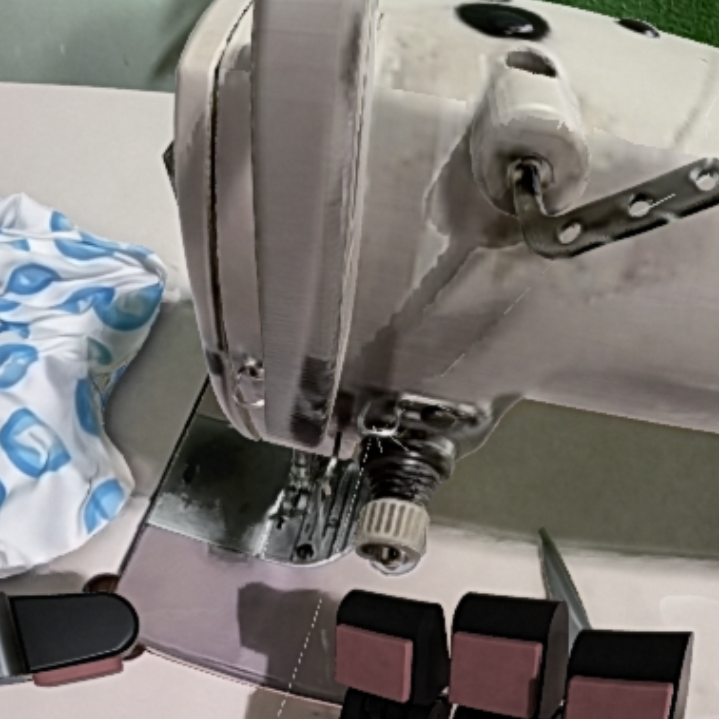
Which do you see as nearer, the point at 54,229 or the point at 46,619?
the point at 46,619

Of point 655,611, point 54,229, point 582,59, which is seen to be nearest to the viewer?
point 582,59

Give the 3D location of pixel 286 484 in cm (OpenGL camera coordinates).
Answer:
(-3.3, -5.9, -27.4)

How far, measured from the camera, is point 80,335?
291 millimetres

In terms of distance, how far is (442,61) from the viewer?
8.6cm

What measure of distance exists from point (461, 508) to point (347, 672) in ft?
0.45

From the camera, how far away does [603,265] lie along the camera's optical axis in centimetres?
9.6

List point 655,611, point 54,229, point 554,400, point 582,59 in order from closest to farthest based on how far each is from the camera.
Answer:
point 582,59 < point 554,400 < point 655,611 < point 54,229

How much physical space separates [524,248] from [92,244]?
29.7 centimetres

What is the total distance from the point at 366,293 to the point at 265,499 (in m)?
0.18

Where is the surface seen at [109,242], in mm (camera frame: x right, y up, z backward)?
(-150, 69, -324)

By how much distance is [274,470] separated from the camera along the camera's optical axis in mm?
277

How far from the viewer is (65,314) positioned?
30.6 cm

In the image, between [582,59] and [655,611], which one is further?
[655,611]

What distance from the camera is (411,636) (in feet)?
0.46

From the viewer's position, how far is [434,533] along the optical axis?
10.47 inches

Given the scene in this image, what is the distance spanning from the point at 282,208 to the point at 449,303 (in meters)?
0.05

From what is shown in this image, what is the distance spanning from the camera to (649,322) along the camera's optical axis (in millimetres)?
102

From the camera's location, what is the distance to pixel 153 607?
0.752ft

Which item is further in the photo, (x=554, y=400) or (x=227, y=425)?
(x=227, y=425)

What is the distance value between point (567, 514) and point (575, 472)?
0.079 feet

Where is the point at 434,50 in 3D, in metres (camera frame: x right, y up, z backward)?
(0.015, 0.050, -0.087)
